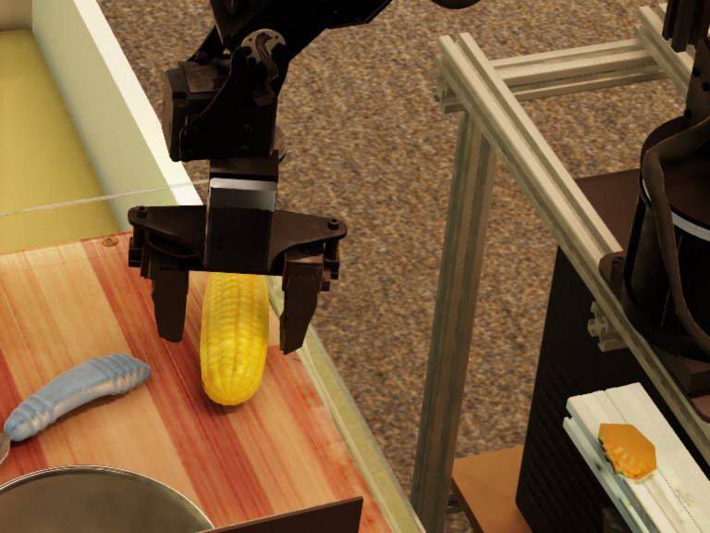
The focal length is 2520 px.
Along the optical axis, what's the offset from the surface at x=287, y=281 to the surface at x=411, y=198?

Looks like 102.7 centimeters.

Let me know the depth of the blue handled metal spoon near x=115, y=376.

It's roughly 116.5 centimeters from the lens.

From the yellow corn cob near x=233, y=327, how far is the surface at x=97, y=357?

My estimate is 7.1 centimeters.

How far does the yellow corn cob near x=233, y=327 lie from the point of view of this shot?

I'd estimate 117.4 centimeters.

